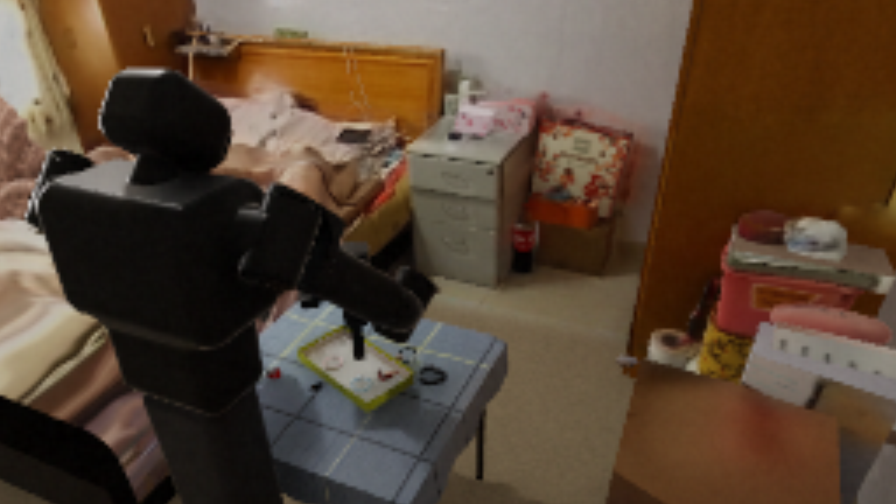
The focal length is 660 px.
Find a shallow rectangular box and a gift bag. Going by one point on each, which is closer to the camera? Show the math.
Shallow rectangular box: pixel (344, 337), depth ≈ 179.3 cm
Gift bag: pixel (586, 155), depth ≈ 272.4 cm
Comparison: 179.3 < 272.4
Answer: shallow rectangular box
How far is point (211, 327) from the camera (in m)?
0.963
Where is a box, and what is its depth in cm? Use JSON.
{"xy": [873, 400], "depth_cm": 143.2}
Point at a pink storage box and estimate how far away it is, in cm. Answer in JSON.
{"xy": [736, 295], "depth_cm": 178.5}
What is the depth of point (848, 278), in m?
1.606
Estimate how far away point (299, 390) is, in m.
1.629
